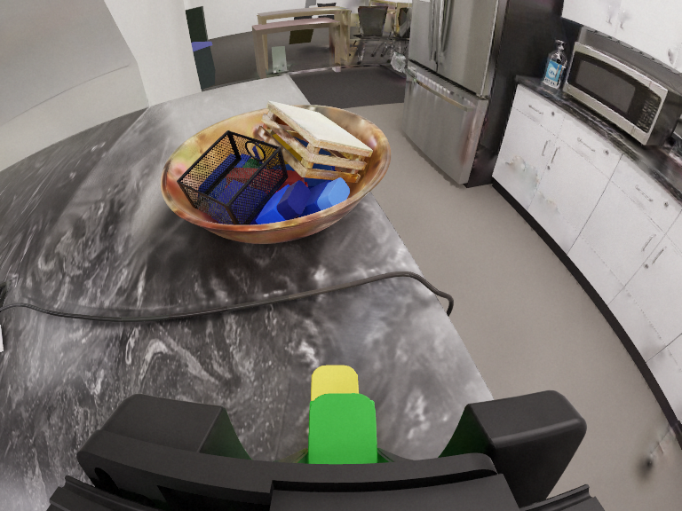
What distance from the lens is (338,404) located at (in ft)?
0.418

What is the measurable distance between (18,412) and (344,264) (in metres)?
0.520

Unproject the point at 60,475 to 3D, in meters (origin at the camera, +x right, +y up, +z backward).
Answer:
(-0.322, -0.254, -0.212)

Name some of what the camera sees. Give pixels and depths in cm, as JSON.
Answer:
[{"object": "dark cable", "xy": [441, 293], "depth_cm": 37.6}]

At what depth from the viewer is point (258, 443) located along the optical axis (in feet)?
0.900

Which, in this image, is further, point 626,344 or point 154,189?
point 626,344

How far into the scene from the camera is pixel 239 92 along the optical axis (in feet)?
2.950

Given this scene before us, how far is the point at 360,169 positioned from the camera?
19.26 inches

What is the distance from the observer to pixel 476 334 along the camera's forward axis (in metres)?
1.412

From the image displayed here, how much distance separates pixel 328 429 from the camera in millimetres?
120

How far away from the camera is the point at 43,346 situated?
0.321m

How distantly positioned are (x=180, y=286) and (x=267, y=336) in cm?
15.0

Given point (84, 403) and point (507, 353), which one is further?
point (507, 353)

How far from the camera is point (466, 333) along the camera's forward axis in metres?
1.418

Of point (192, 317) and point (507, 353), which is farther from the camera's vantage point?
point (507, 353)

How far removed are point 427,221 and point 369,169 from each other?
5.014ft

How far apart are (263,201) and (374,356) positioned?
24.9 cm

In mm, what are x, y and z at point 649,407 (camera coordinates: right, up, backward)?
(1615, -797, -1019)
